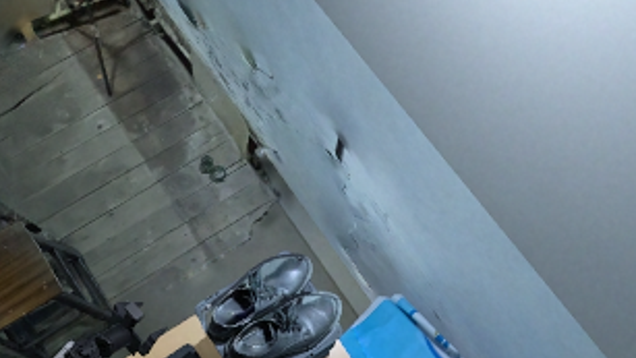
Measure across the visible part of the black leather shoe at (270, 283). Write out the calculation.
Actual size ≈ 29.0 cm
Edge pixels: (203, 328), (309, 258)
Apparent size = √((309 − 203)² + (328 − 258)²) = 127 px
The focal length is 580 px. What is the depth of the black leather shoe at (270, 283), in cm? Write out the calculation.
Depth = focal length × actual size ÷ apparent size = 580 × 29.0 ÷ 127 = 132.4 cm
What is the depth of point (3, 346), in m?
1.981
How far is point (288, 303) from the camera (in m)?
1.295
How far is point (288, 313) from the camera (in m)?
1.263
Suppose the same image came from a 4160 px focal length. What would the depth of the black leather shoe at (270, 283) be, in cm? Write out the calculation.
Depth = focal length × actual size ÷ apparent size = 4160 × 29.0 ÷ 127 = 949.9 cm
